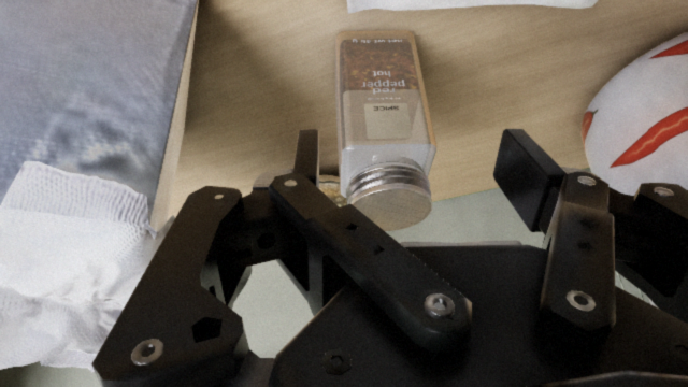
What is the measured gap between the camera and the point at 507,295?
8.6 cm

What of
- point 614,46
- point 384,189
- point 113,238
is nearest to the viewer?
point 113,238

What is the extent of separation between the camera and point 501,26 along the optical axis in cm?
24.0

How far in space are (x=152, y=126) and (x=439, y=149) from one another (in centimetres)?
22.4

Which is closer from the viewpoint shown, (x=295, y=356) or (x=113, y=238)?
(x=295, y=356)

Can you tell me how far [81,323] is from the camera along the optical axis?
0.179m

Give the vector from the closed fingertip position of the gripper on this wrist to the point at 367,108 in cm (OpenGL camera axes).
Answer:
(-1.3, 2.1, -3.4)

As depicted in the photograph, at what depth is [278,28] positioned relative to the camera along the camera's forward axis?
23.4 centimetres

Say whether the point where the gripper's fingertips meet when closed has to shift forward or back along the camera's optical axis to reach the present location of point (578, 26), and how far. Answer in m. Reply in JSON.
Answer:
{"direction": "forward", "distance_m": 0.072}

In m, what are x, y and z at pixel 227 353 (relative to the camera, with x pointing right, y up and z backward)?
(-0.020, -0.027, -0.072)

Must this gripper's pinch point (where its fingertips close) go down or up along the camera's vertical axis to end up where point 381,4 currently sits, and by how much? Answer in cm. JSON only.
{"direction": "up", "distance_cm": 7.5}

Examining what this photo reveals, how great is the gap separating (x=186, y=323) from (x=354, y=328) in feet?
0.098

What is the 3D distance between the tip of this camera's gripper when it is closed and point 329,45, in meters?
0.105

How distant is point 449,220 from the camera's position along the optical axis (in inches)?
15.35

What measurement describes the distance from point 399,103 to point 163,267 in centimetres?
14.6

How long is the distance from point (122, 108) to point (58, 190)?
4.4 centimetres

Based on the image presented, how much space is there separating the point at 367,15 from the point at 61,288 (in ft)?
0.620

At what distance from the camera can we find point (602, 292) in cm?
7.8

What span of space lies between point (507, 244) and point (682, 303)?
0.050m

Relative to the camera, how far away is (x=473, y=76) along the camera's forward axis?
270mm

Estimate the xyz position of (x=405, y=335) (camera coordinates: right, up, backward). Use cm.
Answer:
(1.1, -2.6, -7.7)

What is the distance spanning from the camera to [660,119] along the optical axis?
236mm

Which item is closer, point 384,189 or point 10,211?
point 10,211

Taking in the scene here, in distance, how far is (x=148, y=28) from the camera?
189 mm

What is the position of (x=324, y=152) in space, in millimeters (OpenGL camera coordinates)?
(-15, 32, -328)

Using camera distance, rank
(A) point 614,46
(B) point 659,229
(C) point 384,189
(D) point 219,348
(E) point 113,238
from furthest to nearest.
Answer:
1. (A) point 614,46
2. (C) point 384,189
3. (E) point 113,238
4. (B) point 659,229
5. (D) point 219,348

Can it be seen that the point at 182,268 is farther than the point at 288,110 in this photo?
No
